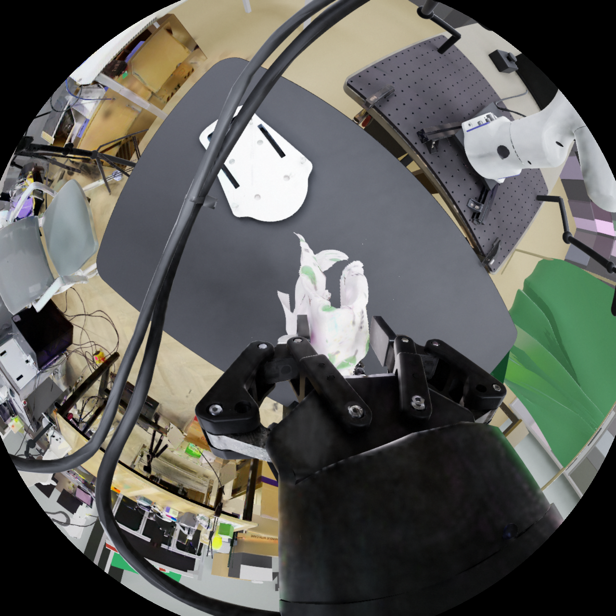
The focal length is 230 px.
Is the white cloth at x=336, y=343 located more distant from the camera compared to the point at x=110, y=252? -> No
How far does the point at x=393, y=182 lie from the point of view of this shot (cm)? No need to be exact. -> 43 centimetres
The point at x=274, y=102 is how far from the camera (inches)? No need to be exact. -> 14 inches
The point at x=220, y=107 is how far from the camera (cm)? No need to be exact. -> 35 centimetres
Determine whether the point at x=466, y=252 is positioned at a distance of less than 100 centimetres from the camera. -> Yes
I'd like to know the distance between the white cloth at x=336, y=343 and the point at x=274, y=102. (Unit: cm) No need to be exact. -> 52 centimetres
